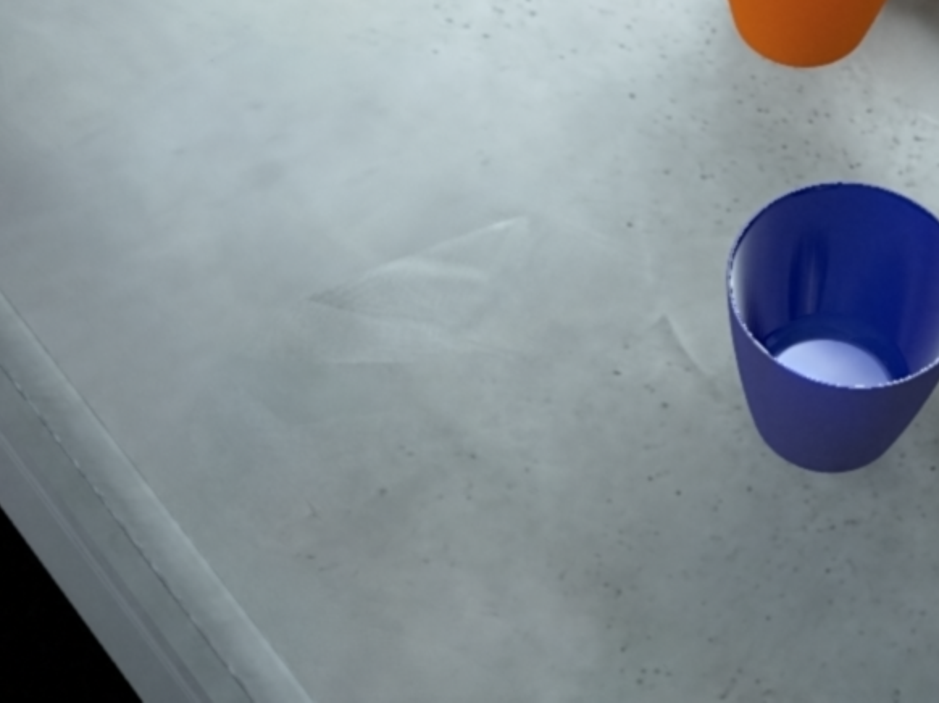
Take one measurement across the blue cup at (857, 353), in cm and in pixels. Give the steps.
Real span ≈ 9.3 cm
Edges: (836, 180), (871, 462)
Apparent span = √((871 − 836)² + (462 − 180)²) = 284 px
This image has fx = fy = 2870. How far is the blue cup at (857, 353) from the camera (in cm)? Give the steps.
Distance from the camera = focal length × real span / apparent span = 2870 × 9.3 / 284 = 94.0 cm
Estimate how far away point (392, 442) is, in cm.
94.6
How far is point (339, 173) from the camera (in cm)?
100.9
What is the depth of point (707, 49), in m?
1.047
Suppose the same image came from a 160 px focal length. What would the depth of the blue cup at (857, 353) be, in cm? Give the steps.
Distance from the camera = focal length × real span / apparent span = 160 × 9.3 / 284 = 5.2 cm
